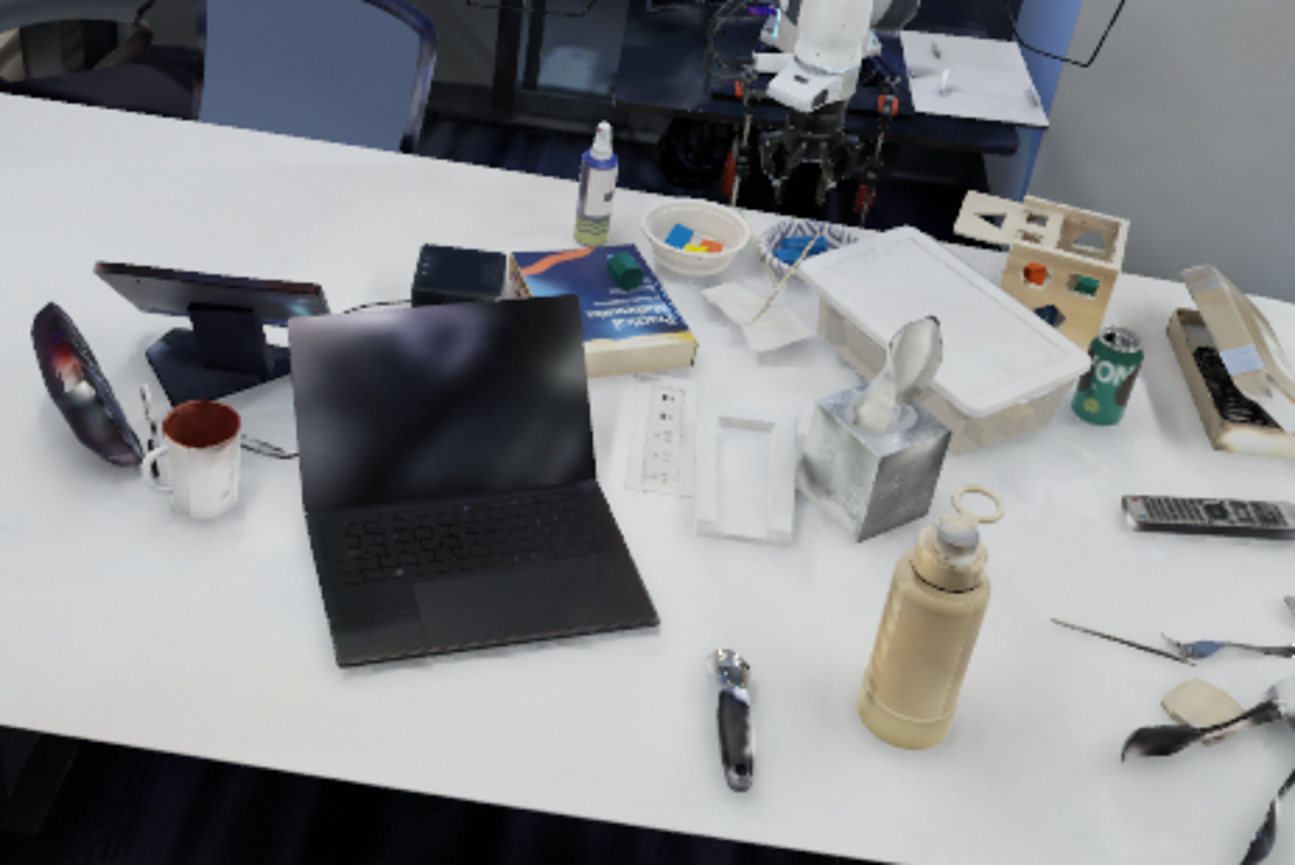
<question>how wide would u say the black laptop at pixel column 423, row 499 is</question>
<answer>0.34 m</answer>
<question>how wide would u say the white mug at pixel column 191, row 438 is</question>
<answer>0.10 m</answer>
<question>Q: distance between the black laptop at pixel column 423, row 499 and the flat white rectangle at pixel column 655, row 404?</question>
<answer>0.36 m</answer>
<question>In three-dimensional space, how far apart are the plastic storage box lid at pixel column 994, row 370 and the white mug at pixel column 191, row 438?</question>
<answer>0.95 m</answer>
